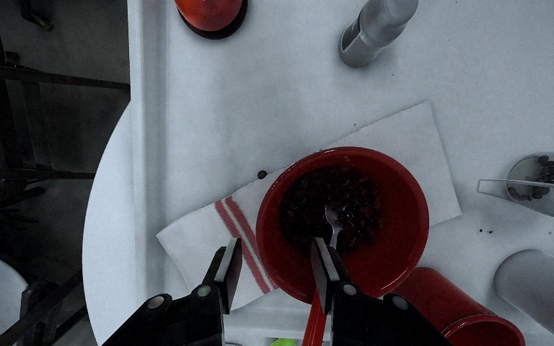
From the hand's current position, the clear jug at (536, 183) is to the right.
Centering the tool tip on the small grey shaker at (394, 14) calls for a sideways translation of 3.3 inches right.
Measured from the fingertips, the dark brown chunks at (353, 221) is 4.7 inches away.
